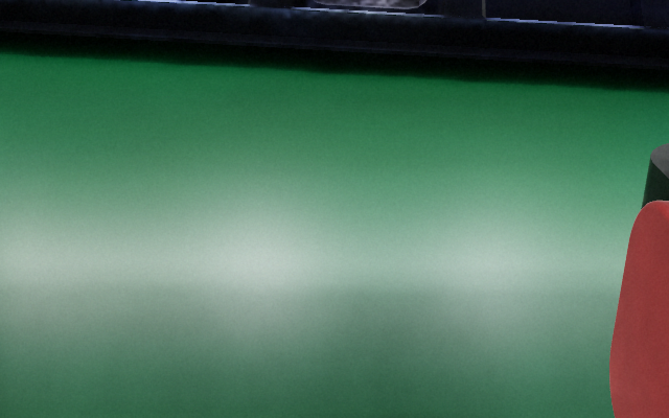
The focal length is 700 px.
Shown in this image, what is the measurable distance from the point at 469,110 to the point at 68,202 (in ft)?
0.499

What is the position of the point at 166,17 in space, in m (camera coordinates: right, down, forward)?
(-0.065, -0.074, 0.271)

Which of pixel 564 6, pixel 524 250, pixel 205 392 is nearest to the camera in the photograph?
pixel 205 392

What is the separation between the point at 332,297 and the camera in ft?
0.771

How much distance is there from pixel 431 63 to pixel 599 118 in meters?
0.068

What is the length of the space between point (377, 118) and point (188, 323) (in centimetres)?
10.3

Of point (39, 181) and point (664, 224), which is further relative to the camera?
point (39, 181)

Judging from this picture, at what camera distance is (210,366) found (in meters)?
0.225

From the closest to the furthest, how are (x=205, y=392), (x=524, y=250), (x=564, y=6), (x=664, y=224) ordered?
(x=664, y=224) → (x=205, y=392) → (x=524, y=250) → (x=564, y=6)

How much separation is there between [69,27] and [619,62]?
0.211 m

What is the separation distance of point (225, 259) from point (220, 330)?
0.025 meters

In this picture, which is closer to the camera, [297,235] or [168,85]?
[297,235]

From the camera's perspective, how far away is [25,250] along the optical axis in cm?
24.4

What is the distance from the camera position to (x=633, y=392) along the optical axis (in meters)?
0.092

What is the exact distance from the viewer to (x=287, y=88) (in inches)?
10.80

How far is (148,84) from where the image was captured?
0.906 feet

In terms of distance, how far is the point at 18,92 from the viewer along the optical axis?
275 millimetres

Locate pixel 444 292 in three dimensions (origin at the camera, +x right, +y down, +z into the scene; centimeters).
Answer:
(3.7, 2.8, 23.5)

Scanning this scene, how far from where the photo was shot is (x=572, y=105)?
269 mm

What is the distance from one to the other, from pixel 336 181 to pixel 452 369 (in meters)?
0.078

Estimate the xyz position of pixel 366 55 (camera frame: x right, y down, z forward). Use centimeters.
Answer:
(1.3, -6.1, 28.1)

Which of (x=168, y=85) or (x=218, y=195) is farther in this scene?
(x=168, y=85)

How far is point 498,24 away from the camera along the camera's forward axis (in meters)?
0.262
